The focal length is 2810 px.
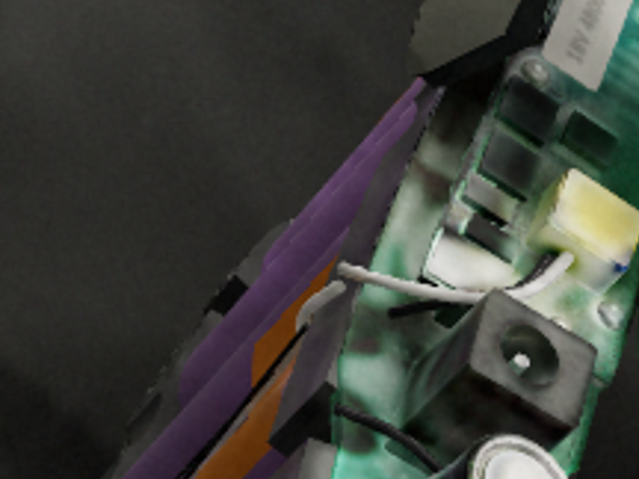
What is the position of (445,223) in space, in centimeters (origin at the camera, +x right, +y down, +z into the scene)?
(1.1, -0.1, 24.5)

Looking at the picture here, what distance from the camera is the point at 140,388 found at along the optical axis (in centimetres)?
36.4

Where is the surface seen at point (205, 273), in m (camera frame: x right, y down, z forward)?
(-0.015, 0.005, 0.379)

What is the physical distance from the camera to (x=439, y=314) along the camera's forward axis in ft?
0.821

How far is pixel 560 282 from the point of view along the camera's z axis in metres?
0.248

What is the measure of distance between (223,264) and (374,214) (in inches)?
4.79

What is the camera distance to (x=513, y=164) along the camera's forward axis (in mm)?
252

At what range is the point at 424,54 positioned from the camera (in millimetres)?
259

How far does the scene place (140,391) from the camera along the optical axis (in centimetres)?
36.4

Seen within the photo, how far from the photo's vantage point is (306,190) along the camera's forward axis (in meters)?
0.396

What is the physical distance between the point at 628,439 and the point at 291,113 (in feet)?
0.221

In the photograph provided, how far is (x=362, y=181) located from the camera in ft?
0.969

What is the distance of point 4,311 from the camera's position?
1.177 feet

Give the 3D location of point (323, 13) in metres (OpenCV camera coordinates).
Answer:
(0.001, -0.034, 0.416)
